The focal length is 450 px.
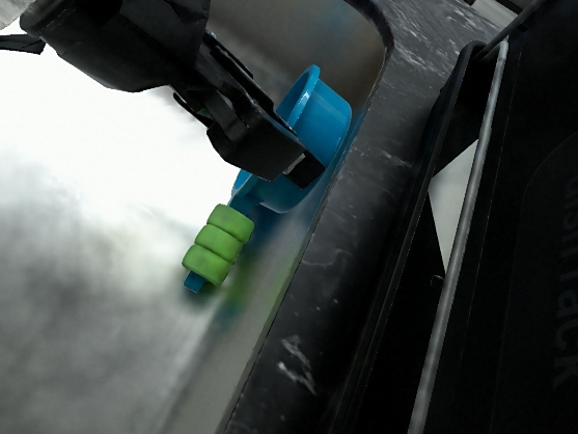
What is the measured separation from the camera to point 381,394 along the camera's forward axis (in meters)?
0.190

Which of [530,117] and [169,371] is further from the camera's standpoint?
[169,371]

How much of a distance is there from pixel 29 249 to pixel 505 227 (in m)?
0.291

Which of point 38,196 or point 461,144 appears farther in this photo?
point 38,196

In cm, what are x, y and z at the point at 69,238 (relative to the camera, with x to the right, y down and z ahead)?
(-15.6, 1.5, 31.5)

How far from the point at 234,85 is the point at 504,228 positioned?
14.3cm

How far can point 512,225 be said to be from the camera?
142 millimetres

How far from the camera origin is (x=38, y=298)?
29.1cm

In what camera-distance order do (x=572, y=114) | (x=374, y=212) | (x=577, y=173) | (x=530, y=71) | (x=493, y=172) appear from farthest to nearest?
(x=374, y=212), (x=530, y=71), (x=493, y=172), (x=572, y=114), (x=577, y=173)

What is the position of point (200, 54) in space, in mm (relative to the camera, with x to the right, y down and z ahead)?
(-40, -74, 203)

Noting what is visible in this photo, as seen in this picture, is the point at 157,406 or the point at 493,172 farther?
the point at 157,406

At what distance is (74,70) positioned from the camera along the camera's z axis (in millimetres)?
377

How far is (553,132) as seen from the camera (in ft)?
0.500

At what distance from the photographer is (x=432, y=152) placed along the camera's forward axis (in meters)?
0.219

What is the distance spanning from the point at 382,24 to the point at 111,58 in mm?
223

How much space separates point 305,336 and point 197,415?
107 mm

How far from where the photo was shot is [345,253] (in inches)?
9.04

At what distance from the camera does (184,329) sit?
0.321 m

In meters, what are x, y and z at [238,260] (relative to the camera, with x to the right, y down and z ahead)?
(-0.041, 0.034, 0.358)

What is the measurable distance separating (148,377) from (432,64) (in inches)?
11.69

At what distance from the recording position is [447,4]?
1.257 ft

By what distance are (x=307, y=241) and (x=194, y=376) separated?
140 mm

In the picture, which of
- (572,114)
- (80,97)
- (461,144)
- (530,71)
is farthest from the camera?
(80,97)
